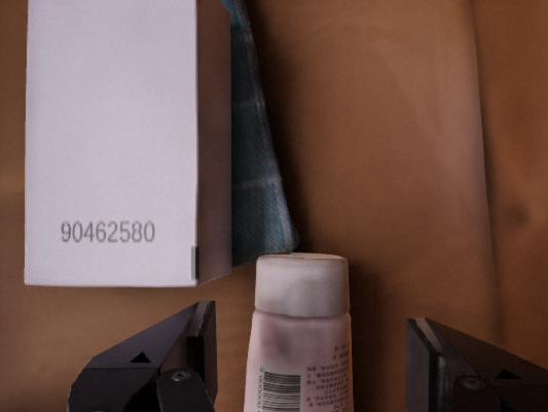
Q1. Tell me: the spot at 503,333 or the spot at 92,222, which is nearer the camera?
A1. the spot at 92,222

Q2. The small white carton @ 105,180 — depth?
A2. ~15.1 centimeters

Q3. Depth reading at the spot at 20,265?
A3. ~19.3 centimeters

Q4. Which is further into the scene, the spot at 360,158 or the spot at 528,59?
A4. the spot at 360,158

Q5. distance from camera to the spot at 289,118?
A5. ~19.6 centimeters

